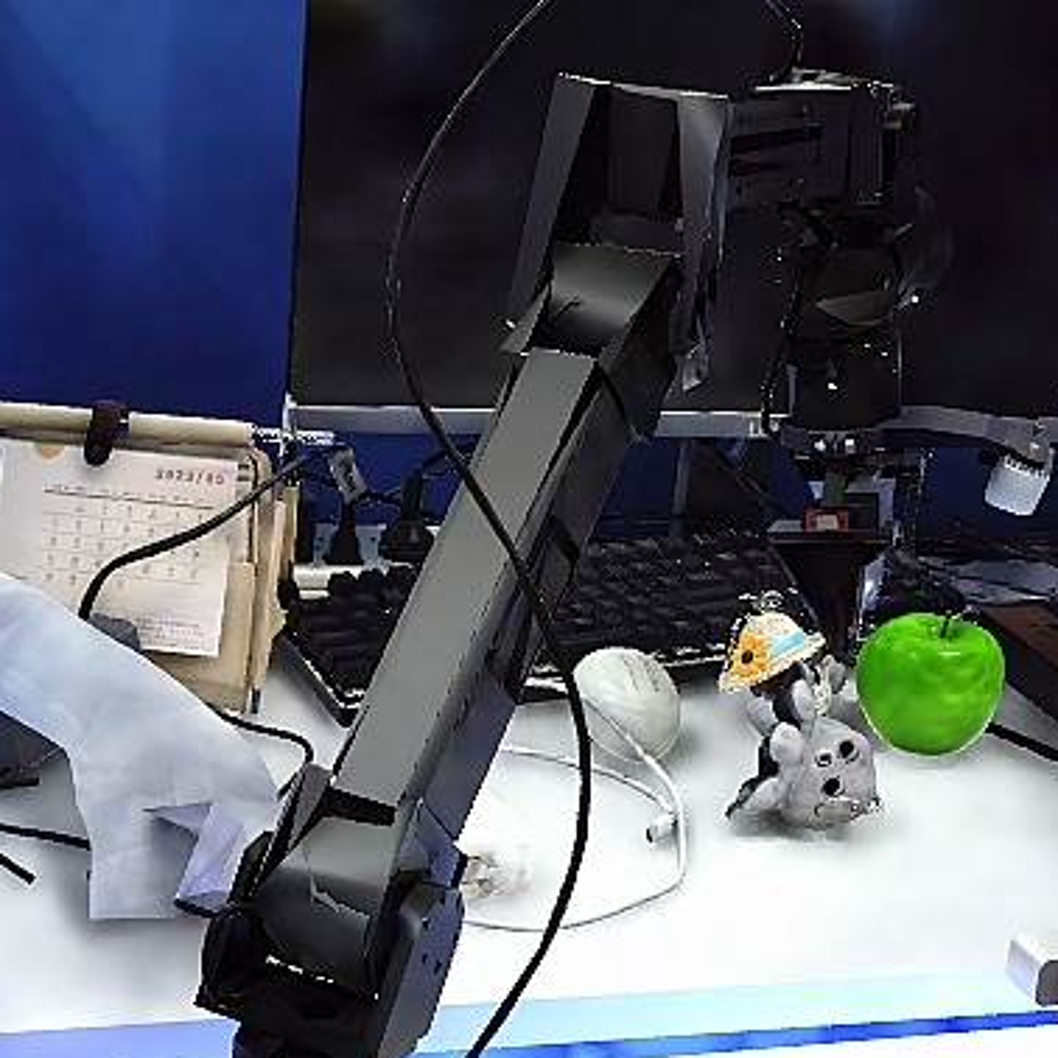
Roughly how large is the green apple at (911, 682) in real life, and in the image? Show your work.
Physical span: about 8.1 cm
Edge pixels: (857, 682), (1002, 682)
Span in pixels = 1002 - 857 = 145 px
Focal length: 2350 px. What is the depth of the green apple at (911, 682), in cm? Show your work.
Depth = focal length * physical span / span in pixels = 2350 * 8.1 / 145 = 131.3 cm
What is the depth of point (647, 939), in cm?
111.7
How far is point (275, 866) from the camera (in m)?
0.87
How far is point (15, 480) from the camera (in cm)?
133.4
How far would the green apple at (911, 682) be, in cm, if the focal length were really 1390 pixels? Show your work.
Depth = focal length * physical span / span in pixels = 1390 * 8.1 / 145 = 77.6 cm
